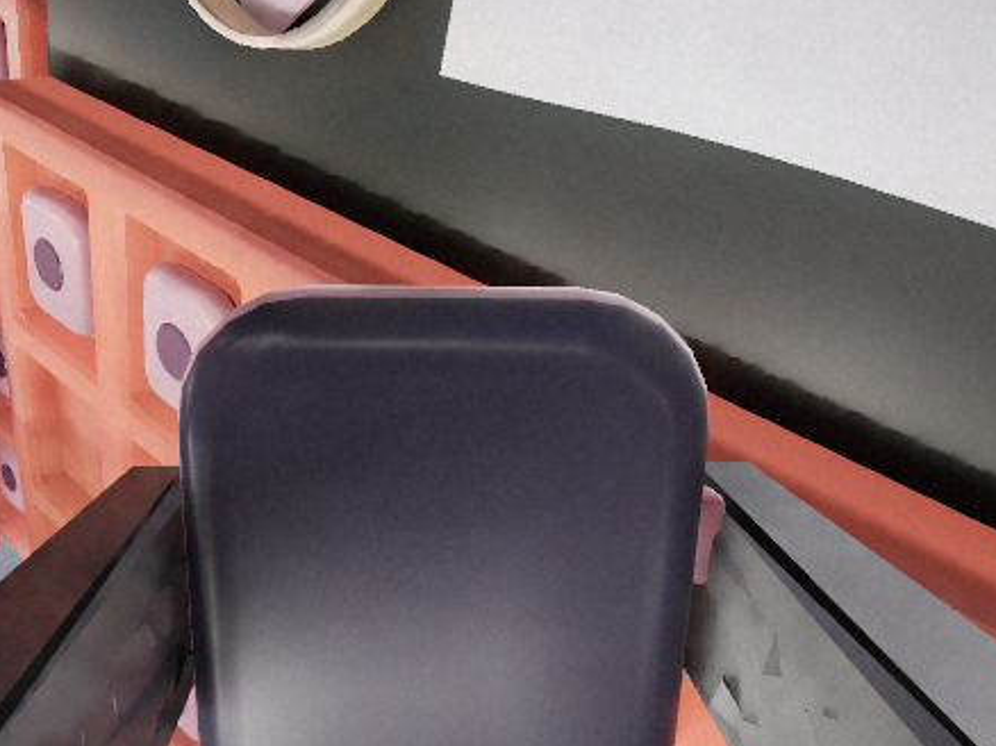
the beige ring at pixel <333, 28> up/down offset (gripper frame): up 63 millimeters
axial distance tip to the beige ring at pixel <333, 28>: 133 millimeters
